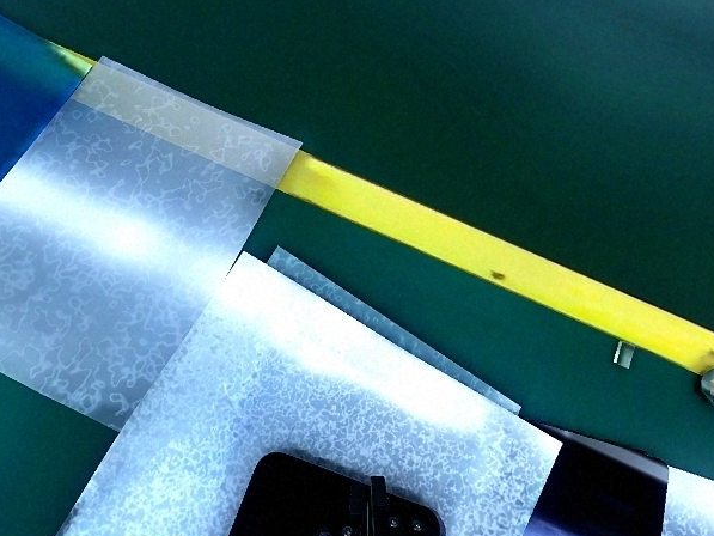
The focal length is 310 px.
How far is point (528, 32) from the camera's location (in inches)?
11.45

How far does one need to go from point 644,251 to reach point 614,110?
0.440 ft

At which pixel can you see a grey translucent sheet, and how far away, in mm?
(92, 335), 237 mm

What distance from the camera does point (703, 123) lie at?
0.284m

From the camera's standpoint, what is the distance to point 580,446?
23.2 cm

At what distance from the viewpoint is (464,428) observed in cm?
20.8

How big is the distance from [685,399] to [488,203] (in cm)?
22.2

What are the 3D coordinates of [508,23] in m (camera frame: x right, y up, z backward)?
(0.147, 0.235, -0.292)

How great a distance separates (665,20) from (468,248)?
31.3 cm

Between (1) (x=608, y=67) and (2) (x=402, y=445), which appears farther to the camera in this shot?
(1) (x=608, y=67)

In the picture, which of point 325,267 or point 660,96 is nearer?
point 325,267

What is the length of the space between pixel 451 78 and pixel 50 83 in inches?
13.69

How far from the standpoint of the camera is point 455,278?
0.832ft

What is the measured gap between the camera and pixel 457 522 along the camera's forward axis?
20.3 cm

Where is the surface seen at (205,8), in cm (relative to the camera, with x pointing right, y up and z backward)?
(-13.9, 23.9, -28.4)

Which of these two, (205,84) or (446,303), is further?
(205,84)

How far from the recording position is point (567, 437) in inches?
9.17

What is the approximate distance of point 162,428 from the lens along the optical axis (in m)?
0.208
